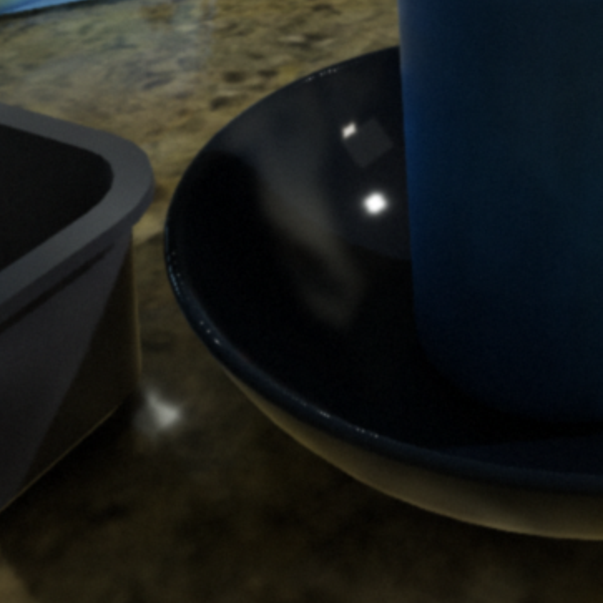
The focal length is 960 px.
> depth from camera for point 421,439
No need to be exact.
about 18 centimeters
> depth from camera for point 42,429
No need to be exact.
about 18 centimeters
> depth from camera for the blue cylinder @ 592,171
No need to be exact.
about 14 centimeters
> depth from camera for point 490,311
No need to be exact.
about 17 centimeters
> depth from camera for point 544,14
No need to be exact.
about 13 centimeters
